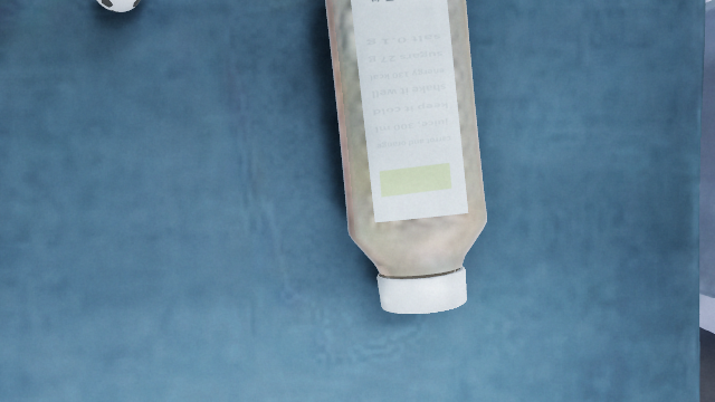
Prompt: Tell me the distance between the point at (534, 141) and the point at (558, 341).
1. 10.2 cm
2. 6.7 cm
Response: 1. 10.2 cm

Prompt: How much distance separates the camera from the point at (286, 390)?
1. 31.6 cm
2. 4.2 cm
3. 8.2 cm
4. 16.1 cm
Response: 1. 31.6 cm

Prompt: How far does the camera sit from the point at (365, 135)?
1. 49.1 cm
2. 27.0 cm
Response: 2. 27.0 cm

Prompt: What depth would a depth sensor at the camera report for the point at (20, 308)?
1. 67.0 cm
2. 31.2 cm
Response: 2. 31.2 cm

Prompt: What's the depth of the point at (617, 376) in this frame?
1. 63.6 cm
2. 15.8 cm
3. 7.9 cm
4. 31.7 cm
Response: 4. 31.7 cm

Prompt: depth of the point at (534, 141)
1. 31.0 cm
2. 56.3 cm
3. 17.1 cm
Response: 1. 31.0 cm

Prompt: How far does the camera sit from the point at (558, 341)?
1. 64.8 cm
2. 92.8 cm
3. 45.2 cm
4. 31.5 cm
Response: 4. 31.5 cm

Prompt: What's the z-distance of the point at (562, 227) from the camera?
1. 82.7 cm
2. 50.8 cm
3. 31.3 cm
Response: 3. 31.3 cm

